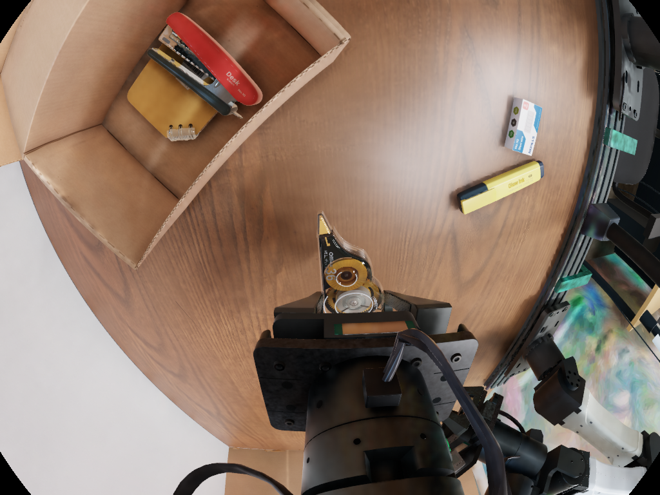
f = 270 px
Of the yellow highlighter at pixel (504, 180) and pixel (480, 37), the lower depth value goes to pixel (480, 37).
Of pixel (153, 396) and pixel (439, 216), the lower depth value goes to pixel (439, 216).
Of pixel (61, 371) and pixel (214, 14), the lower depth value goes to pixel (214, 14).
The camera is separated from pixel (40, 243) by 21.5 centimeters.
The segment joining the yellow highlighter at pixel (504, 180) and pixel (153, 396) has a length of 70.3 centimeters.
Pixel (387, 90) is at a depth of 18.9 centimeters.
